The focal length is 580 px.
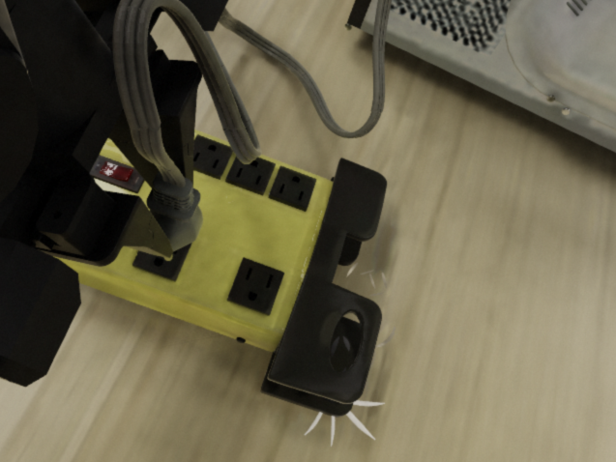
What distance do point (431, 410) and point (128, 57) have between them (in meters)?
0.286

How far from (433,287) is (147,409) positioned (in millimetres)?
207

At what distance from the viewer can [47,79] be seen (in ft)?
0.573

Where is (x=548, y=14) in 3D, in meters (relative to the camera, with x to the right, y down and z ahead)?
(0.163, -0.146, 0.409)

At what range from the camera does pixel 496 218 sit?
0.454 meters

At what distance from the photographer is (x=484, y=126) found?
499 mm

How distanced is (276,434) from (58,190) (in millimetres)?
202

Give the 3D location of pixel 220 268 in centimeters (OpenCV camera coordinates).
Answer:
(-5.1, 2.2, 33.7)

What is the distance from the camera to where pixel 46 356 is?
18.3 cm

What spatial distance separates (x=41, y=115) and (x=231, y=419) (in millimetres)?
217

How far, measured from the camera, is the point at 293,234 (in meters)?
0.357

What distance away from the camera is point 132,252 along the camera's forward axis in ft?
1.085

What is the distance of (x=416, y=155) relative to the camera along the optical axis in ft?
1.529

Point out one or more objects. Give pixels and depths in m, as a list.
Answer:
- gray cord (128,71): 0.174 m

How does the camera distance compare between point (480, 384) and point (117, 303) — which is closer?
point (117, 303)

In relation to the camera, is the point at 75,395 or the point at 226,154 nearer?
the point at 75,395

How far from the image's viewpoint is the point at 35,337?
6.99 inches
